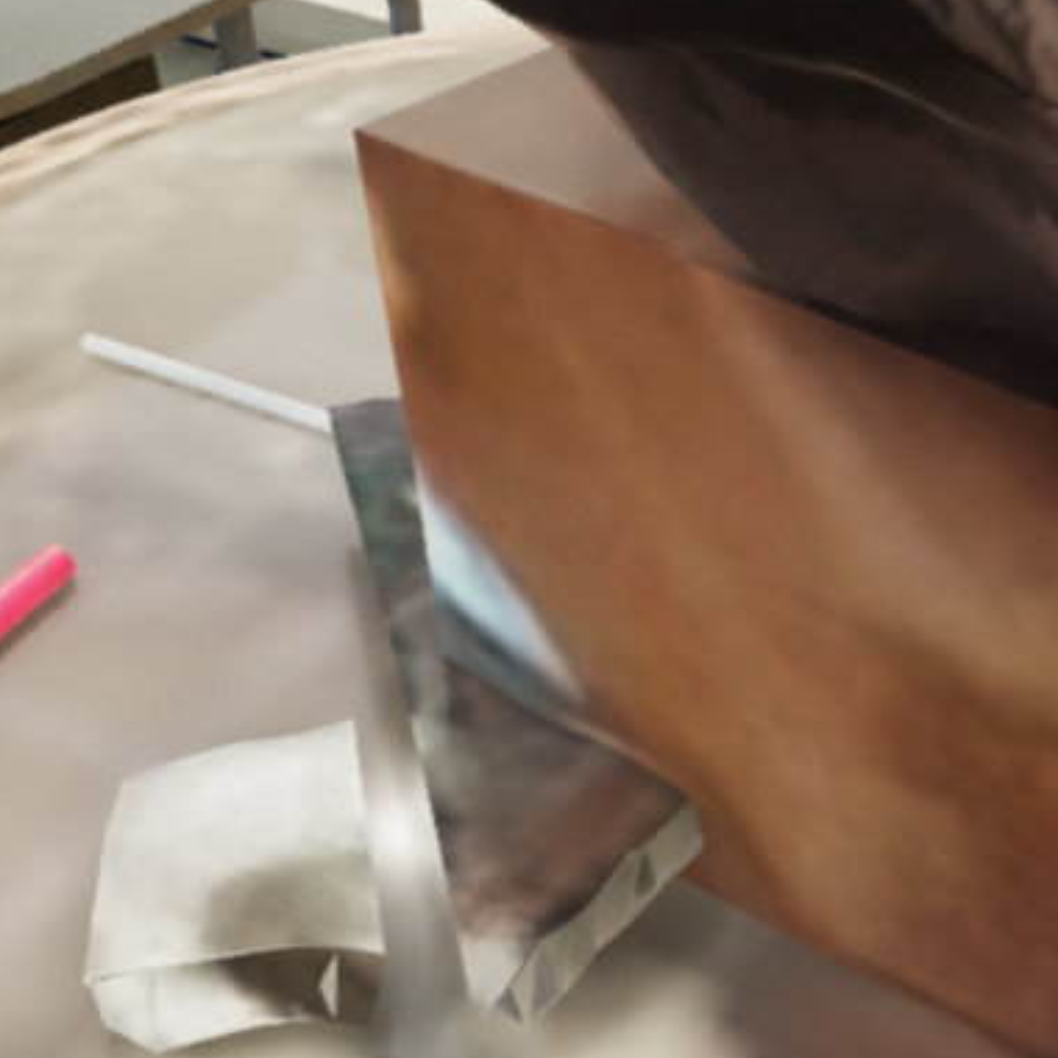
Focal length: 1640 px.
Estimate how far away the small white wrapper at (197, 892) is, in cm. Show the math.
Real span ≈ 4.2 cm
Endpoints: (94, 906), (372, 871)
Apparent span = √((372 - 94)² + (906 - 871)²) = 280 px
Distance from the camera = focal length × real span / apparent span = 1640 × 4.2 / 280 = 24.6 cm
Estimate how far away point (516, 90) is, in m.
0.234
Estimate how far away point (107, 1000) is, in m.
0.245
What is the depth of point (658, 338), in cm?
20.9
